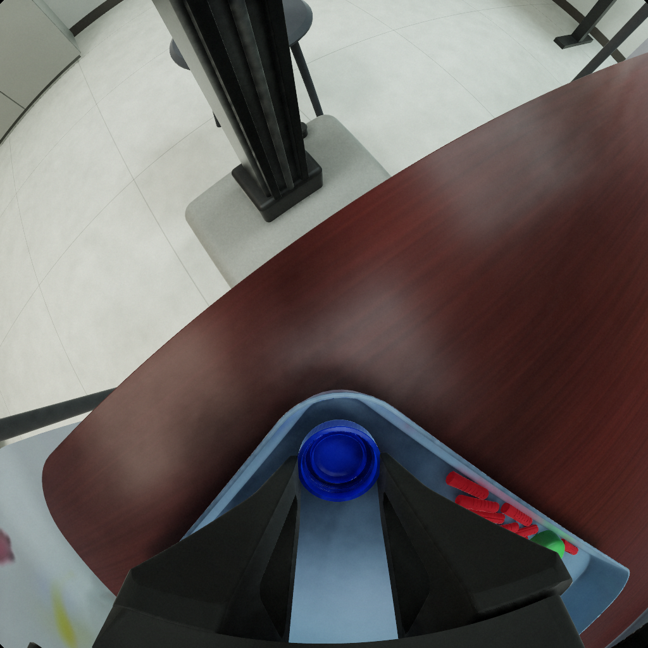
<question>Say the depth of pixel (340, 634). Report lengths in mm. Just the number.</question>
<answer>127</answer>
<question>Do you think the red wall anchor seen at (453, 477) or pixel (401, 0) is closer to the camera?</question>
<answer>red wall anchor seen at (453, 477)</answer>
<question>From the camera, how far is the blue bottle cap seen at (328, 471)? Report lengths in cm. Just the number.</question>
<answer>11.0</answer>
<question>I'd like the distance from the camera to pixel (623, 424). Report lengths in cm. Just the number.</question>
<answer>12.7</answer>
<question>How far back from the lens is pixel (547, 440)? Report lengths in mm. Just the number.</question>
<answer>128</answer>
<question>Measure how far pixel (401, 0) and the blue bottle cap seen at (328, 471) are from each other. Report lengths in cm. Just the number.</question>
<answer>179.0</answer>
